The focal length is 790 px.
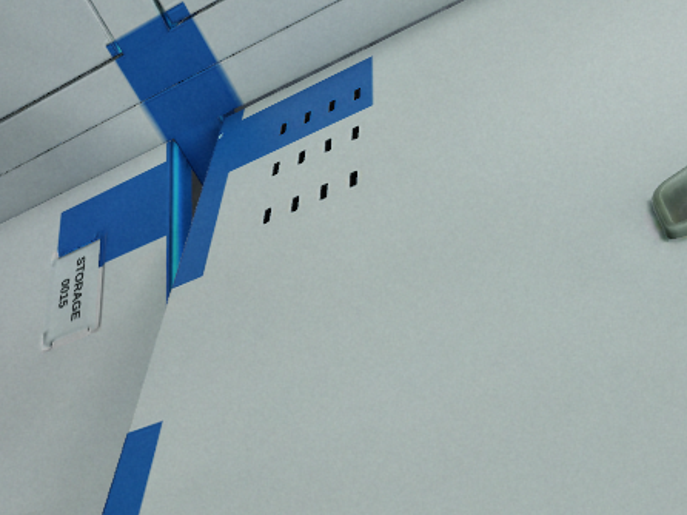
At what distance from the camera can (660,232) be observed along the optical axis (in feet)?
0.671

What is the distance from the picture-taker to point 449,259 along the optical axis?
0.237 m

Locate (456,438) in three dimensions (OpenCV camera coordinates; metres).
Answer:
(0.027, 0.043, 0.188)

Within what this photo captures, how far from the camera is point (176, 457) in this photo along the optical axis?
232 millimetres

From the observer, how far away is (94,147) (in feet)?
1.412

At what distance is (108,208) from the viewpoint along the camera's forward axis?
420 millimetres

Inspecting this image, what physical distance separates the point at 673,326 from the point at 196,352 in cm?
15.2

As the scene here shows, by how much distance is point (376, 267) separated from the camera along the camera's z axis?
0.252 meters

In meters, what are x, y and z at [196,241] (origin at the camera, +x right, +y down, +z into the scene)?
(-0.062, -0.007, 0.327)

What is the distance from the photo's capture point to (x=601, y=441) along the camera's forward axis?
169mm

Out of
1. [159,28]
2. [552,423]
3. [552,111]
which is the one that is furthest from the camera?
[159,28]

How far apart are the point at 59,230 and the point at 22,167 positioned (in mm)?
46

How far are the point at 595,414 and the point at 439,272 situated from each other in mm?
72

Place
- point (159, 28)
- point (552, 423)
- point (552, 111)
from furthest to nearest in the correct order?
1. point (159, 28)
2. point (552, 111)
3. point (552, 423)

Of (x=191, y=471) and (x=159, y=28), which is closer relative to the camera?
(x=191, y=471)

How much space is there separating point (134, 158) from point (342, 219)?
0.193 meters

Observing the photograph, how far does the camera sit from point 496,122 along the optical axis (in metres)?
0.280

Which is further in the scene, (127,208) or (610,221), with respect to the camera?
(127,208)

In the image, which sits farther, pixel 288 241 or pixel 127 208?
pixel 127 208

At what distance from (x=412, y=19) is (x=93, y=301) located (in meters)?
0.210

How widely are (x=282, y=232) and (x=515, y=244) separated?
0.100 metres

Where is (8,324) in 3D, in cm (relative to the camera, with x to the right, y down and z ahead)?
(-18.0, 3.6, 41.3)

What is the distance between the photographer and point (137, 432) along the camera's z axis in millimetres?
250
